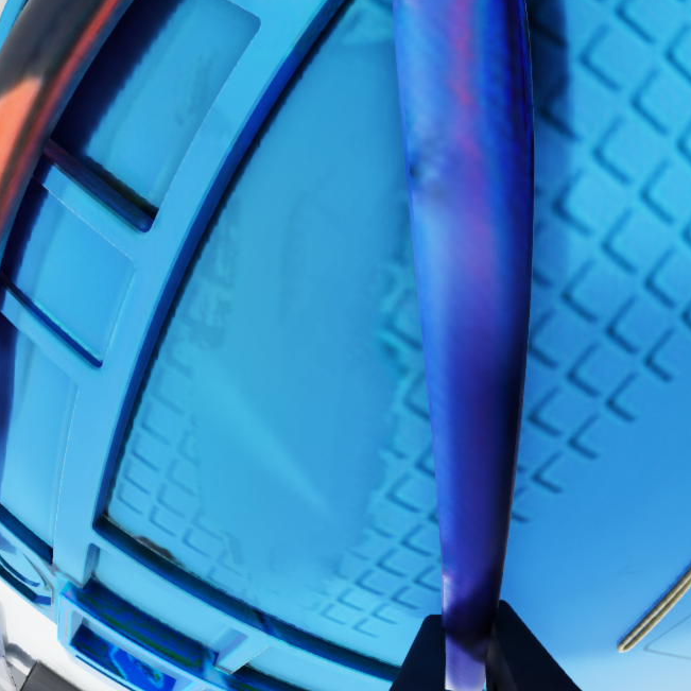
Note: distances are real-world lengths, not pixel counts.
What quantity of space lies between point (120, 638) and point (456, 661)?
8.5 centimetres

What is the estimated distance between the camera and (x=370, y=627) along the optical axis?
0.285 feet

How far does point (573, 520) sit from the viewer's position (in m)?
0.065

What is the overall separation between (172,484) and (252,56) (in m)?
0.068

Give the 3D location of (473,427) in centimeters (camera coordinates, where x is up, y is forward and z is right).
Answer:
(-0.9, 4.7, 1.3)

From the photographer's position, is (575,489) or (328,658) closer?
(575,489)

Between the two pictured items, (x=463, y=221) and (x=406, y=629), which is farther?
(x=406, y=629)

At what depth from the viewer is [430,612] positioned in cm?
8.1

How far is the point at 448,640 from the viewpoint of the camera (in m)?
0.070

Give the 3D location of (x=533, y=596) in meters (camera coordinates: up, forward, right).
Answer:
(-0.048, 0.075, 0.033)

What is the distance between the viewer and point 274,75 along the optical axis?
0.043 metres

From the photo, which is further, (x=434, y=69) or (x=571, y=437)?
(x=571, y=437)

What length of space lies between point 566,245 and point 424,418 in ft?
0.095

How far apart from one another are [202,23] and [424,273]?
41 mm

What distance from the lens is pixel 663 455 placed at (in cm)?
5.7

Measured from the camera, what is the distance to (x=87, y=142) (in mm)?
55

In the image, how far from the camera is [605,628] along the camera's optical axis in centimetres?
7.8

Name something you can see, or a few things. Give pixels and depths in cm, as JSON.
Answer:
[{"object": "blue plastic pry stick", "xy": [470, 247], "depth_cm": 3.9}]
